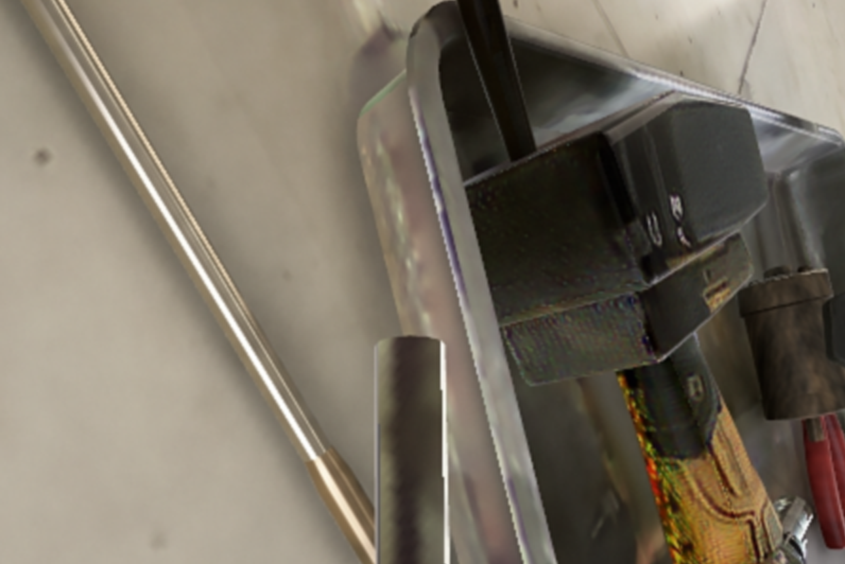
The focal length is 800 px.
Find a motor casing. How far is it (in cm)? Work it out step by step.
Position in the image: (794, 317)
Edges: (777, 267), (817, 440)
Apparent size = √((817 − 777)² + (440 − 267)²) = 178 px
Actual size ≈ 10.7 cm
Depth = focal length × actual size / apparent size = 800 × 10.7 / 178 = 48.1 cm
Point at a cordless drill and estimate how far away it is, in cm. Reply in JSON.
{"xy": [562, 275], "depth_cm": 26.4}
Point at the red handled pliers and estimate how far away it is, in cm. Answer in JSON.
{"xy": [838, 510], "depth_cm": 52.2}
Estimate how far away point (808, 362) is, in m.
0.461
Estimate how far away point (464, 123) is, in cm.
32.1
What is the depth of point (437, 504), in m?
0.099
